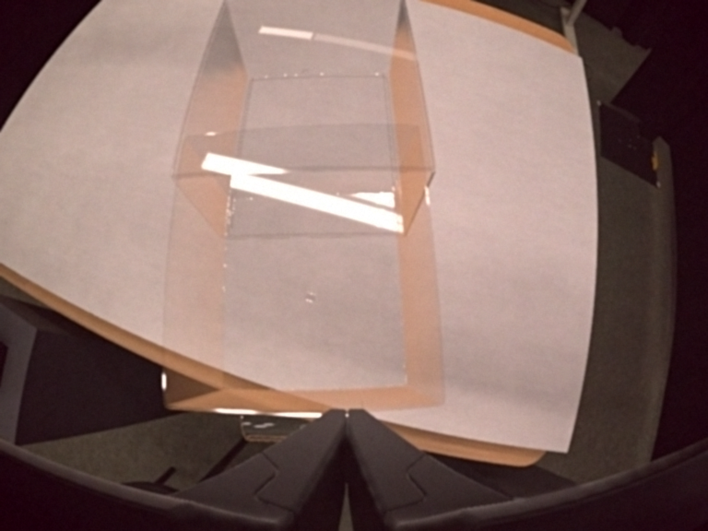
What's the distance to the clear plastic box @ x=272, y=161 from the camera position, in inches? 7.7
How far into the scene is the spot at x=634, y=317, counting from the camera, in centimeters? 99.3
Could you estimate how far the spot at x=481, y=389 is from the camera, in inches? 10.6
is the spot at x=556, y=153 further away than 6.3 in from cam Yes.
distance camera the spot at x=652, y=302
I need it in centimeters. 100.9
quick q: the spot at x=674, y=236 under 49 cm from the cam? No.
